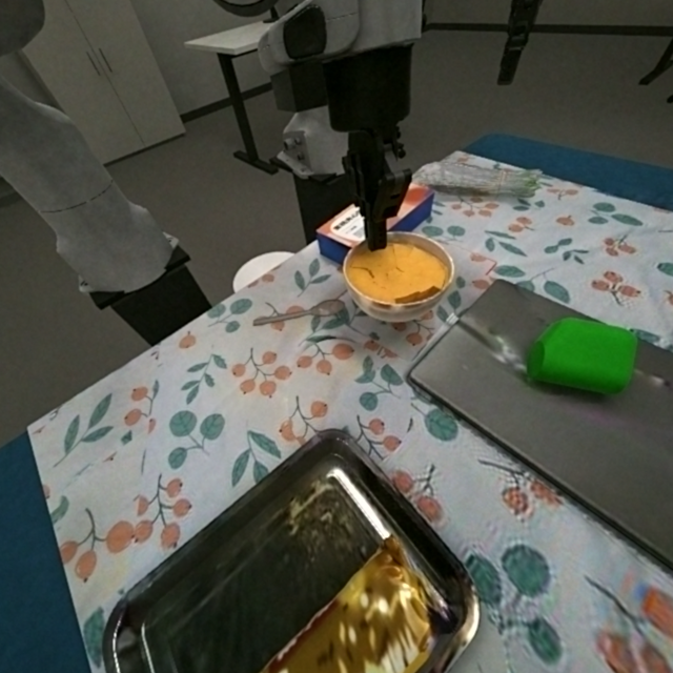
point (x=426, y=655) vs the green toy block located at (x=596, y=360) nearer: point (x=426, y=655)
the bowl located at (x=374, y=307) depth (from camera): 30.3 centimetres
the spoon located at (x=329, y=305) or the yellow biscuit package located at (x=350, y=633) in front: the yellow biscuit package
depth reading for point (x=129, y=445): 32.7 centimetres
